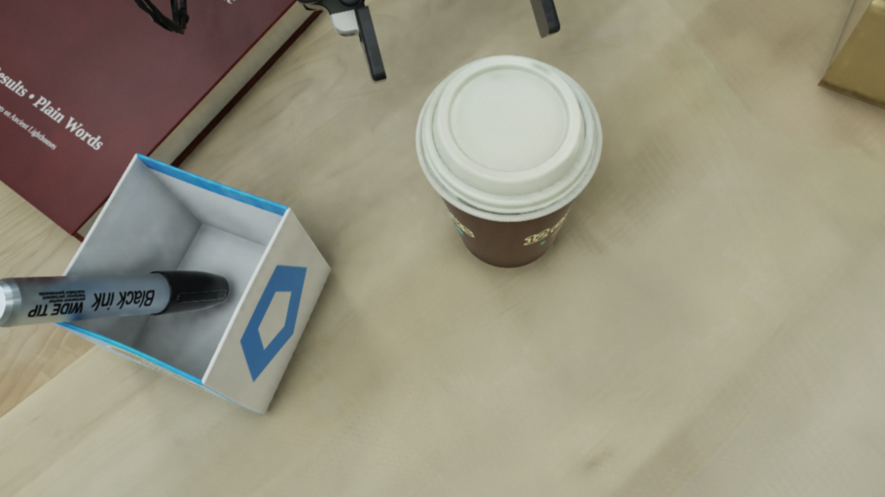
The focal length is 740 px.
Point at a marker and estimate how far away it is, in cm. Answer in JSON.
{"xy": [26, 309], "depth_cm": 31.4}
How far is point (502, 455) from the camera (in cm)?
39.1
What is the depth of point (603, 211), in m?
0.45
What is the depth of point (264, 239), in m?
0.43
